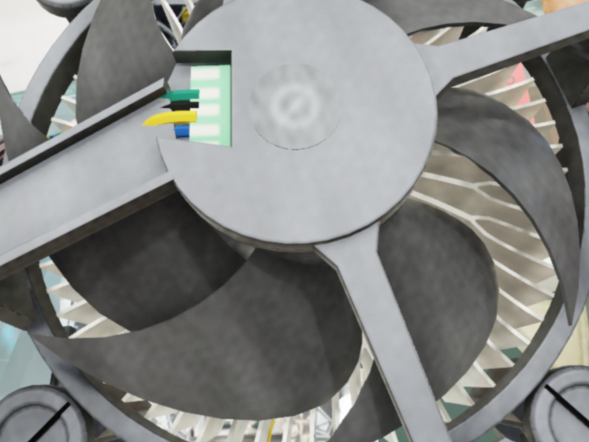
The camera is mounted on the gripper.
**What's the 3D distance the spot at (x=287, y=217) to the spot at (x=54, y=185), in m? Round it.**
0.03m.

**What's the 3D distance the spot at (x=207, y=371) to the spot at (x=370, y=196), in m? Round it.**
0.03m.

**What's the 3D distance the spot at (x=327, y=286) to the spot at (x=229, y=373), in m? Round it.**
0.02m.

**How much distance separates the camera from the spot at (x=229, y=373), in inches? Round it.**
3in.

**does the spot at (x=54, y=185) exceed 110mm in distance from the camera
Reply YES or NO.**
NO.

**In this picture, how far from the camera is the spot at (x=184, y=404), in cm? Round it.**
7cm.

